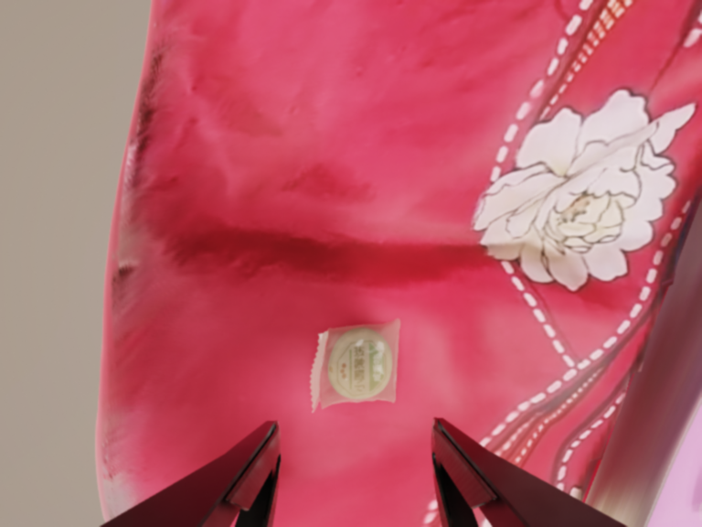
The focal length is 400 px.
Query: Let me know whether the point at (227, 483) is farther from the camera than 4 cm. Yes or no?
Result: Yes.
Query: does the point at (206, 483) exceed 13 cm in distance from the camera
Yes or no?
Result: No.
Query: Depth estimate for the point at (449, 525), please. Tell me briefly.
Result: Close to 12.0 cm.
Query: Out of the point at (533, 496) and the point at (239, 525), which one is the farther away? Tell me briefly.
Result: The point at (239, 525) is deeper.
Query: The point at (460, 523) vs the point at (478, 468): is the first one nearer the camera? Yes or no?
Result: No.
